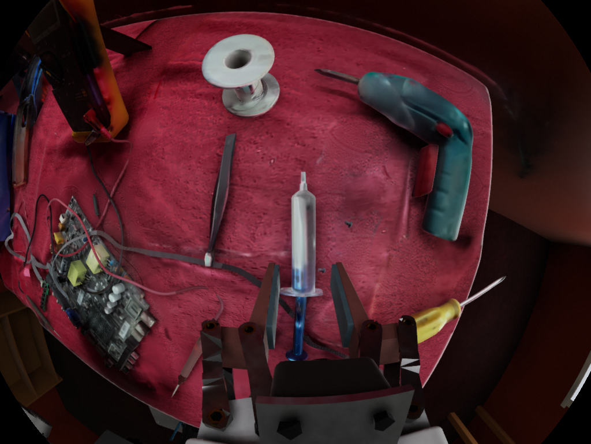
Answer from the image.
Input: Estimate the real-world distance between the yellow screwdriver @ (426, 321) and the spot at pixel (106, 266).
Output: 32.4 centimeters
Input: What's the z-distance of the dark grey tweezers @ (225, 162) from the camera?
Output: 18.1 centimeters
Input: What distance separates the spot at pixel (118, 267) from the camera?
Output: 18.0 centimeters
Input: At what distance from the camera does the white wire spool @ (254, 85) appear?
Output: 15.7 centimeters
